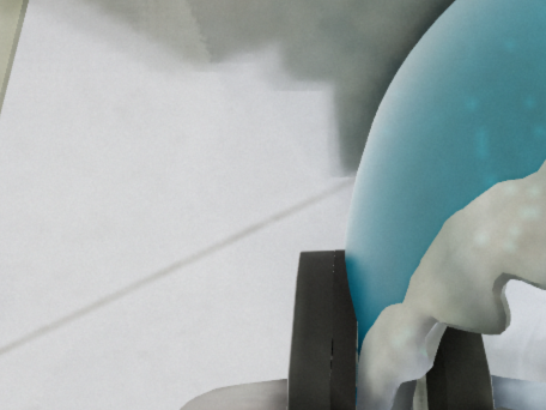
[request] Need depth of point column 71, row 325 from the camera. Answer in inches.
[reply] Roughly 8.3 in
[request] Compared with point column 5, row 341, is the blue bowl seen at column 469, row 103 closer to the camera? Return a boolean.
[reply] True
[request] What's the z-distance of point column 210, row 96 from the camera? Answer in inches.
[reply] Roughly 7.2 in
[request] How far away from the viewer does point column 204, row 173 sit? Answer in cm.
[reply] Roughly 19.3 cm
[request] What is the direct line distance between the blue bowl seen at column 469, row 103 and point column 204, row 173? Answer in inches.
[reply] Roughly 2.1 in
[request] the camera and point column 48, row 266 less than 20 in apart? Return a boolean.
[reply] True
